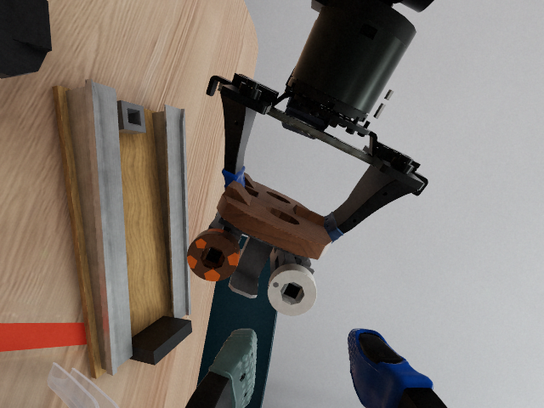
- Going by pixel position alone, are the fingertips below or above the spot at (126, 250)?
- Below.
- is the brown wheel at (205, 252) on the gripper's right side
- No.
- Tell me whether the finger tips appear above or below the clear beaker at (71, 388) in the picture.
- Above.
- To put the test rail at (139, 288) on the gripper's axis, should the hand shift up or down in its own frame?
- Down.
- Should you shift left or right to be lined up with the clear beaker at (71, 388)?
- Left.
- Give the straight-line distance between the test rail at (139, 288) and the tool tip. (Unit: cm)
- 24.7 cm.
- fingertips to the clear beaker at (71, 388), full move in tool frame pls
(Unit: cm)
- Left: 16.2 cm, then down: 10.4 cm, then forward: 3.8 cm.
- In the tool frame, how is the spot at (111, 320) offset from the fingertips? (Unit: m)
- Left: 0.159 m, then down: 0.096 m, then forward: 0.092 m.
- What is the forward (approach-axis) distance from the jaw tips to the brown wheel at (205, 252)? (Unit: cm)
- 6.0 cm.
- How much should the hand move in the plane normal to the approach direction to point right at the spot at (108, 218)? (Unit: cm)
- Left: 16.0 cm, then down: 1.1 cm.
